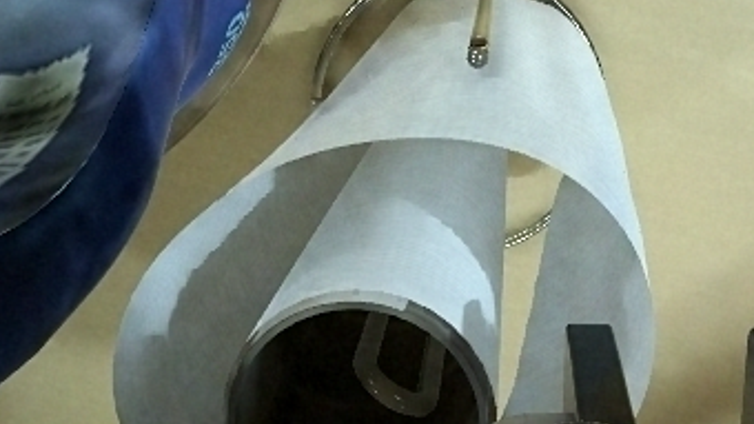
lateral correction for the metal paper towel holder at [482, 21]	left
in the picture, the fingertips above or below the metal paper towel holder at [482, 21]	below
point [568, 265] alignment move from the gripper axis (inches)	0.4 left and 1.0 down
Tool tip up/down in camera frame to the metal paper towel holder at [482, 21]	up
